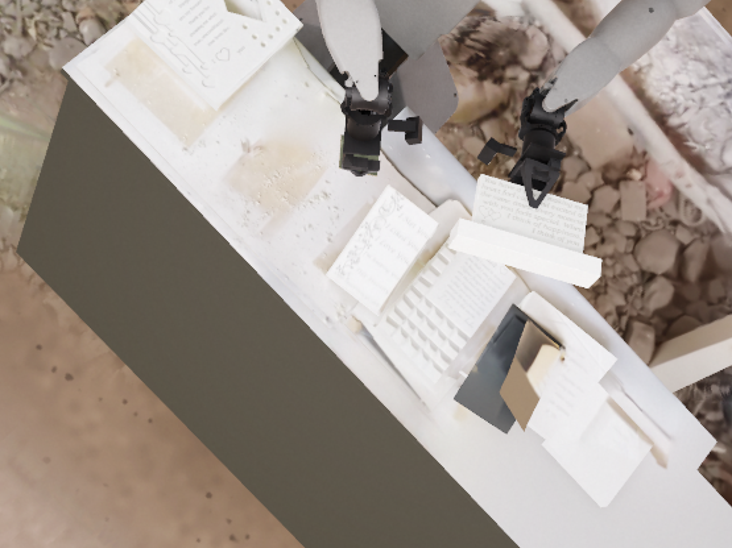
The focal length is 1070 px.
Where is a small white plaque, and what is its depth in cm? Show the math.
Location: (392, 232)
Edges: (352, 295), (415, 204)
Apparent size = √((415 - 352)² + (295 - 204)²) = 111 px
Physical size ≈ 19.5 cm
Depth = focal length · physical size / apparent size = 1070 · 19.5 / 111 = 188.0 cm
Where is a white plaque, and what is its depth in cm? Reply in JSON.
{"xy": [548, 253], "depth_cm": 182.2}
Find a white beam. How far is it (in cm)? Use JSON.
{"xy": [670, 368], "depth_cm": 314.7}
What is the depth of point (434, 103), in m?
2.80
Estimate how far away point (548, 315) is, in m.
2.00
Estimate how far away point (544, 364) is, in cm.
195.8
